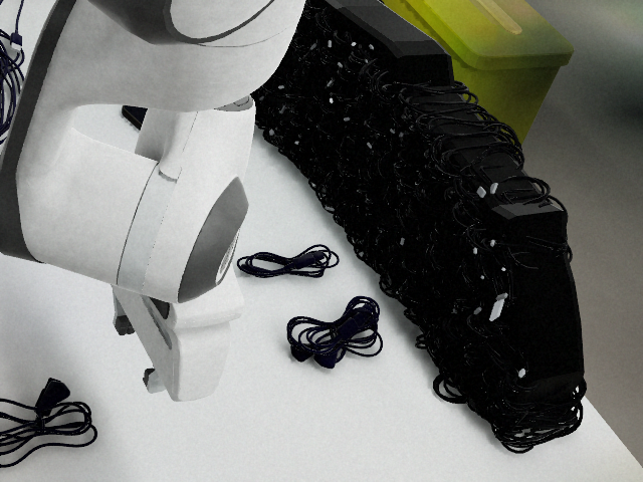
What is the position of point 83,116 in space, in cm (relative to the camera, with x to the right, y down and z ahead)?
(-28.8, -15.1, 142.4)

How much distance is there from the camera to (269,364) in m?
1.175

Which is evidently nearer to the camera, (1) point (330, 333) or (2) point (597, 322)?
(1) point (330, 333)

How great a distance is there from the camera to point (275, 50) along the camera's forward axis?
64.3 centimetres

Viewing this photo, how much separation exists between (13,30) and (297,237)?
50.1 cm

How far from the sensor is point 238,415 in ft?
3.648

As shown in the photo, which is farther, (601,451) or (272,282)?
(272,282)

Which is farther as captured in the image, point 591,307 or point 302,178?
point 591,307

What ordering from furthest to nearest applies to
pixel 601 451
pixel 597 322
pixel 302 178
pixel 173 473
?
pixel 597 322 → pixel 302 178 → pixel 601 451 → pixel 173 473

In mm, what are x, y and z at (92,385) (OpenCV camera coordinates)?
(-214, 135, 1097)

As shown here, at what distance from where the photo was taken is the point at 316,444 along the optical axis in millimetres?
1108

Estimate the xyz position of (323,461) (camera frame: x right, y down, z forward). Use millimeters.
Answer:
(1, 206, 1093)

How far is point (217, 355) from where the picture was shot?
947mm

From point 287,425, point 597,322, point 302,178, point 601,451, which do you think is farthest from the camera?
point 597,322

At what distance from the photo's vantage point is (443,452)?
114.0 centimetres

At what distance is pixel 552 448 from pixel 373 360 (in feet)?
0.658

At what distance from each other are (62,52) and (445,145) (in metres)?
0.620

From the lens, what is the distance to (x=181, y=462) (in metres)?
1.052

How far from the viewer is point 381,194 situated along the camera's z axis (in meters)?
1.318

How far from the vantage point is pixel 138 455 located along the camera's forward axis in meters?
1.046

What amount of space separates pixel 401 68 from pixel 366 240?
0.638ft

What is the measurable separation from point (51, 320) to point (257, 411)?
0.726 ft

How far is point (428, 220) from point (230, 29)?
2.488ft
